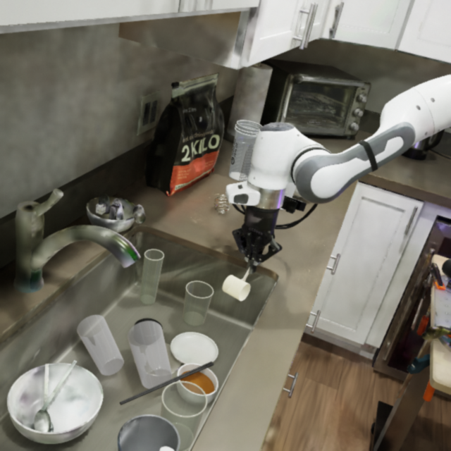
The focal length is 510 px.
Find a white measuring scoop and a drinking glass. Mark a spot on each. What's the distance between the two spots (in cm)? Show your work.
White measuring scoop: pixel (232, 284), depth ≈ 120.0 cm
Drinking glass: pixel (192, 306), depth ≈ 128.1 cm
Gap across the image ≈ 11.8 cm
Depth gap = 128.1 - 120.0 = 8.1 cm
Straight-line distance = √(gap across the image² + depth gap²) = √(11.8² + 8.1²) = 14.3 cm
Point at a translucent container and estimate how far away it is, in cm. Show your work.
Pixel: (95, 335)
Opposite edges: (86, 317), (114, 373)
Span in pixels = √((114 - 86)² + (373 - 317)²) = 63 px
Actual span ≈ 14.7 cm
Distance from the camera = focal length × actual span / span in pixels = 510 × 14.7 / 63 = 119.0 cm
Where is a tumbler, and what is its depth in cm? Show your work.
Pixel: (155, 265)
Opposite edges: (148, 304), (154, 249)
Span in pixels = √((154 - 148)² + (304 - 249)²) = 55 px
Actual span ≈ 15.0 cm
Distance from the camera = focal length × actual span / span in pixels = 510 × 15.0 / 55 = 139.1 cm
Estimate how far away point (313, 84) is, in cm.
215.8
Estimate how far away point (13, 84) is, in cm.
95.0
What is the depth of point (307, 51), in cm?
256.1
